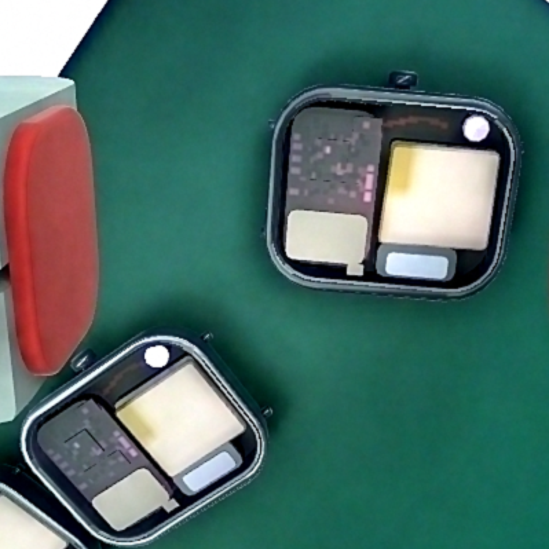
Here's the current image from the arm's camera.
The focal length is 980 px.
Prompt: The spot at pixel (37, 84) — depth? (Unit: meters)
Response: The spot at pixel (37, 84) sits about 0.137 m away.

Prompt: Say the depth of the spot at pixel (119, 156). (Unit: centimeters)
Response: 19.0 cm from the camera.

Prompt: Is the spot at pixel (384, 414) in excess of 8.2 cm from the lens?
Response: Yes.

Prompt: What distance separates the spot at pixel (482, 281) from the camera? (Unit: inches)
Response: About 7.2 in from the camera.

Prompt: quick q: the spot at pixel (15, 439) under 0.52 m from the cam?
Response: Yes.

